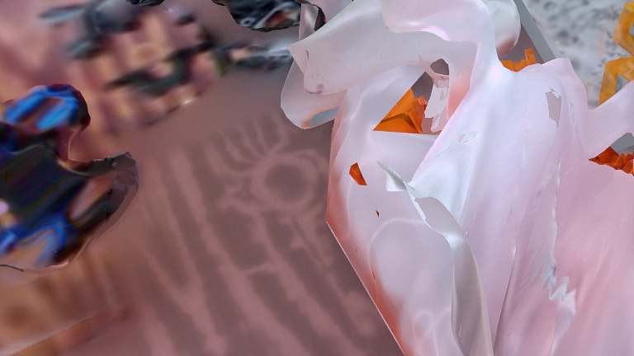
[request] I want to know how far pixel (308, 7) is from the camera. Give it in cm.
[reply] 100.4 cm.
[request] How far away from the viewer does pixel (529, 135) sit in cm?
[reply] 88.6 cm.
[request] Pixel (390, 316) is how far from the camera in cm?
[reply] 96.7 cm.
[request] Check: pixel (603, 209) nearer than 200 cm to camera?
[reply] Yes.
